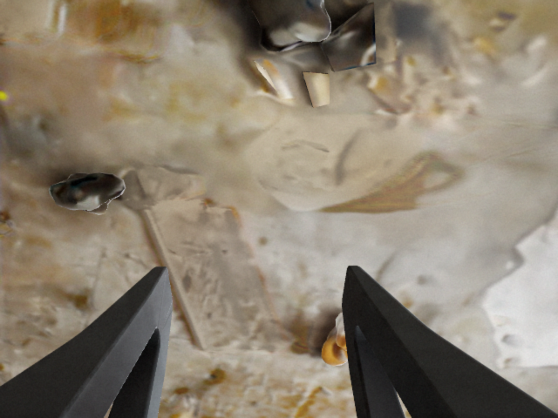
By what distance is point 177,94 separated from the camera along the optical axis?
0.188 m

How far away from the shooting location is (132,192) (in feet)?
0.667

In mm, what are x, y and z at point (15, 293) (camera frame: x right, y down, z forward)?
(-133, 43, 219)

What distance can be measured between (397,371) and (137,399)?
2.14 inches

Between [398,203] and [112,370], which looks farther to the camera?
[398,203]

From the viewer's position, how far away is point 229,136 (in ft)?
0.646

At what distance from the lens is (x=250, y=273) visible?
0.737ft

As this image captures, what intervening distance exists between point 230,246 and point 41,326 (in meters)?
0.110

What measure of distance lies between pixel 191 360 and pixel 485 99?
0.666 ft

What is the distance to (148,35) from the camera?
0.178 meters

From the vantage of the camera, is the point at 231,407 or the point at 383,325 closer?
the point at 383,325

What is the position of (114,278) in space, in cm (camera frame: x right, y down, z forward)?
(-8.3, 3.5, 22.0)

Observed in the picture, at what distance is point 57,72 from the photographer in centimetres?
18.1

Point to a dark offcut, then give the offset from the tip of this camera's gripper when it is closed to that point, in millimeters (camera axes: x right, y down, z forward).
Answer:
(343, 55), offset (32, -83, 69)

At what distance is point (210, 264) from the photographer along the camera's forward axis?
8.70 inches

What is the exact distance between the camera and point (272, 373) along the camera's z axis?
251 mm

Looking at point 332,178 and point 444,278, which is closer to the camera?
point 332,178

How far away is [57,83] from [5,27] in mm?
27
